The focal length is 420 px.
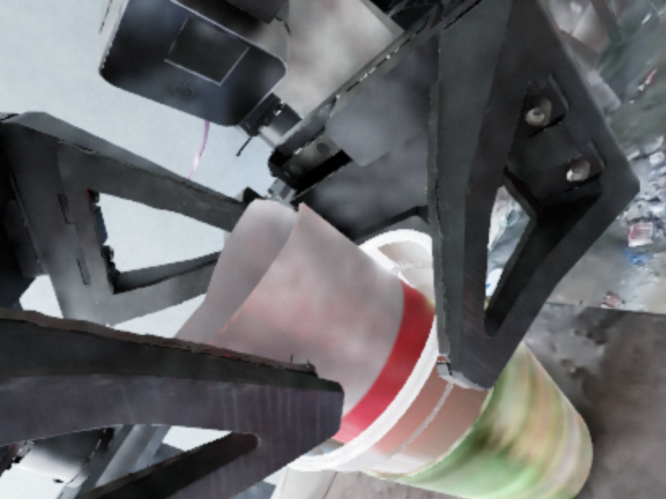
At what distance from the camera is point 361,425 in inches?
3.92

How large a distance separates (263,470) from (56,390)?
0.037 m

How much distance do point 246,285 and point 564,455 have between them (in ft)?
0.382

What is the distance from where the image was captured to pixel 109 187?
0.434ft

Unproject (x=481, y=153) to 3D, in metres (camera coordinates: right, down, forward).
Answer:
(0.030, -0.019, 0.084)

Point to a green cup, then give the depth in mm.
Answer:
[548, 446], 118 mm

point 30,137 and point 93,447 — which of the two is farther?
point 93,447

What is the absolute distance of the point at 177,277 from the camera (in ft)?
0.479

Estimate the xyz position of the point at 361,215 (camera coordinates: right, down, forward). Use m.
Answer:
(0.013, -0.014, 0.180)

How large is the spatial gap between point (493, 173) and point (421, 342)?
44mm

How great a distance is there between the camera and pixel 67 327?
6.2 cm

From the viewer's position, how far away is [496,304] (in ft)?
0.300

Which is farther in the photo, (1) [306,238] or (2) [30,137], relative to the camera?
(2) [30,137]

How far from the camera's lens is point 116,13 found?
0.114m

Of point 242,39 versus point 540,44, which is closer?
point 540,44

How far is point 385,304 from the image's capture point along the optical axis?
0.099 metres

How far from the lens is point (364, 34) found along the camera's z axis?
0.139 meters

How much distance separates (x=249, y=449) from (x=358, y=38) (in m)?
0.125
